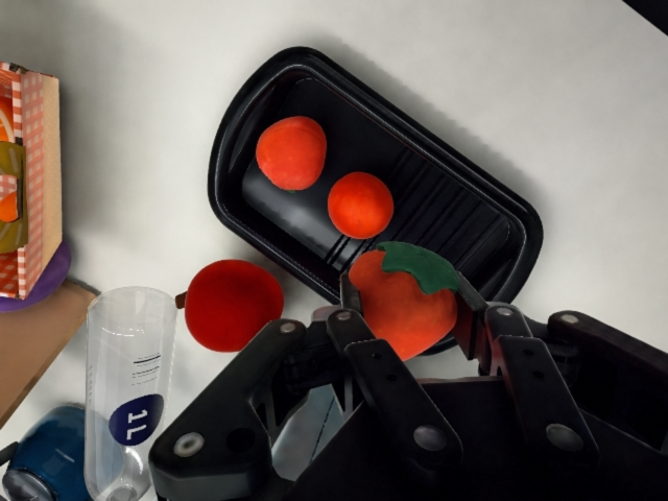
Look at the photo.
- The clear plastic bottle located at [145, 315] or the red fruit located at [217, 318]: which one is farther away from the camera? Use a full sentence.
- In this photo, of the clear plastic bottle located at [145, 315] and the red fruit located at [217, 318], the more distant one is the clear plastic bottle.
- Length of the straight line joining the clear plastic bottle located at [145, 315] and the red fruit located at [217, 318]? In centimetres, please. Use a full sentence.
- The estimated distance from the red fruit located at [217, 318] to the clear plastic bottle located at [145, 315] is 10.2 cm.
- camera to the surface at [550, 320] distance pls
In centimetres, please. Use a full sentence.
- The surface at [550, 320] sits 12.2 cm from the camera.
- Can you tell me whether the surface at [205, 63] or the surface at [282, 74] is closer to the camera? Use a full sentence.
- Comparing the surface at [205, 63] and the surface at [282, 74], the smaller distance from the camera belongs to the surface at [282, 74].
